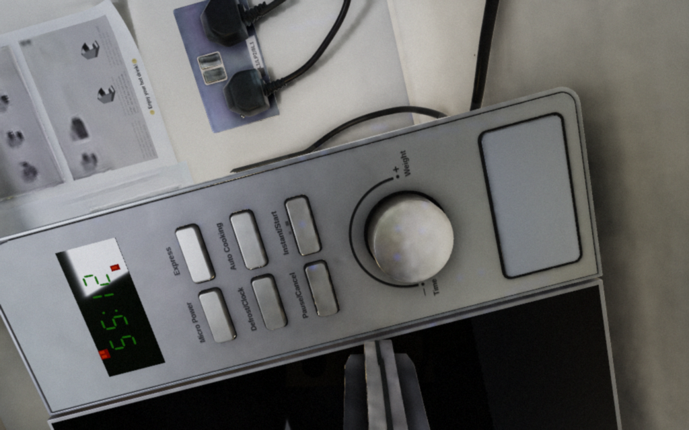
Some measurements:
Input: i need the depth for the black power cord at x=339, y=19
A) 38 cm
B) 19 cm
Output: A
Input: What's nearer the camera in this picture, point x=517, y=217 or the black plug at x=240, y=91?
A) the black plug at x=240, y=91
B) point x=517, y=217
Output: B
Input: Camera-to-point x=424, y=124 range?
A) 13 cm
B) 25 cm
Output: A
